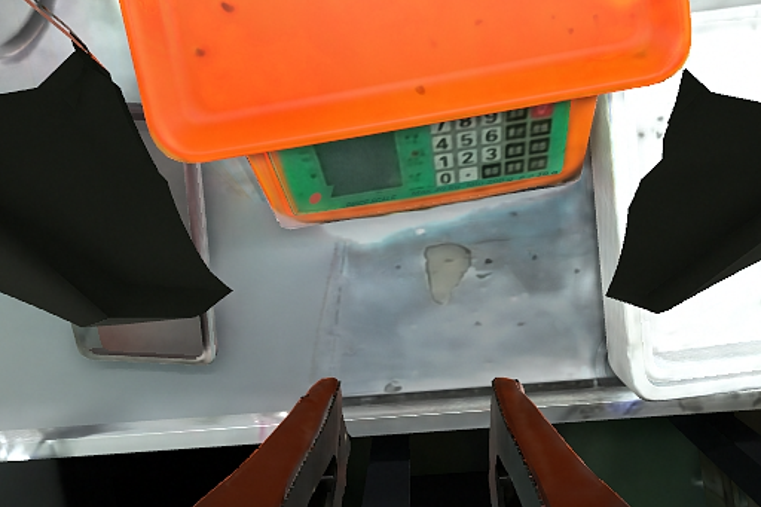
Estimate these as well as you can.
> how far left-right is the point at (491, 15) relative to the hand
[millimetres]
39 to the right
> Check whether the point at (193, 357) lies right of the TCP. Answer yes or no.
no
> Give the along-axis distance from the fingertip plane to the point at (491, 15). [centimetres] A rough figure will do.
25
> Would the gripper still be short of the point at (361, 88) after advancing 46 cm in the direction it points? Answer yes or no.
no
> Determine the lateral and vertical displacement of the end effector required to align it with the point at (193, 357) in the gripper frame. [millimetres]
174 to the left, 198 down
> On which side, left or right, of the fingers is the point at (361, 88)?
left
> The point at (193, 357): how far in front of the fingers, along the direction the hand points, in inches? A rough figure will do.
10
